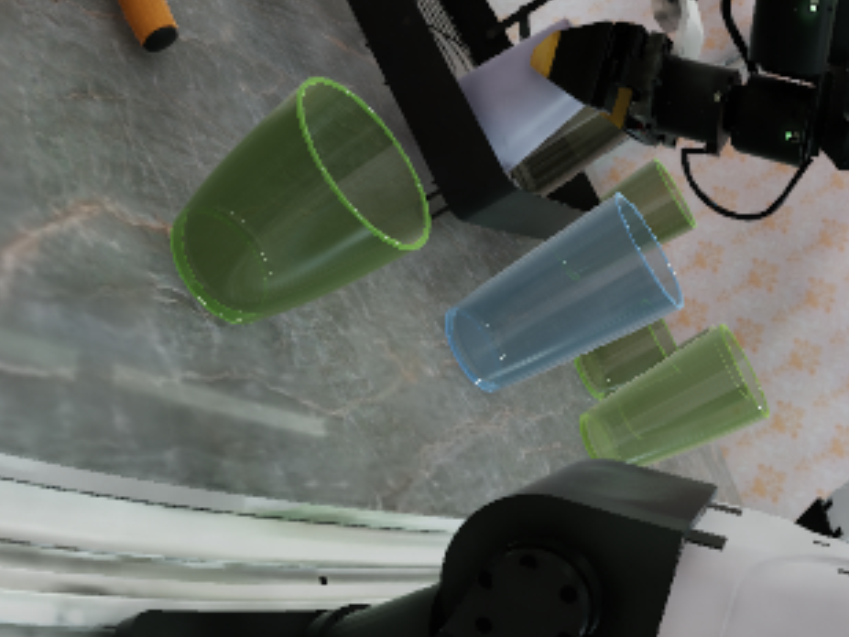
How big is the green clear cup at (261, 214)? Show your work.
Real size ~ 11.5 cm
Edge pixels: (173, 259), (401, 145)
Size in pixels = sqrt((401 - 173)**2 + (259 - 145)**2) = 255 px
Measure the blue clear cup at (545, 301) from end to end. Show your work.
Real size ~ 15.7 cm
Edge pixels: (451, 349), (659, 245)
Size in pixels = sqrt((659 - 451)**2 + (349 - 245)**2) = 233 px
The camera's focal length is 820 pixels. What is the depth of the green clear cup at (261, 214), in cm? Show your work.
Depth = focal length * real size / size in pixels = 820 * 11.5 / 255 = 37.0 cm
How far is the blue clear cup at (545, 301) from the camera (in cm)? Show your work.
Depth = focal length * real size / size in pixels = 820 * 15.7 / 233 = 55.3 cm
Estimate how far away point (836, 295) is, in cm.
110.9
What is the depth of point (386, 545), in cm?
39.2
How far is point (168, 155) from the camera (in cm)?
37.6
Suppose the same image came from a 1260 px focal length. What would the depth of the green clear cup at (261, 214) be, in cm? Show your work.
Depth = focal length * real size / size in pixels = 1260 * 11.5 / 255 = 56.8 cm
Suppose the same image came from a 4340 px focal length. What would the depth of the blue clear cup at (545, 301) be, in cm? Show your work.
Depth = focal length * real size / size in pixels = 4340 * 15.7 / 233 = 292.4 cm
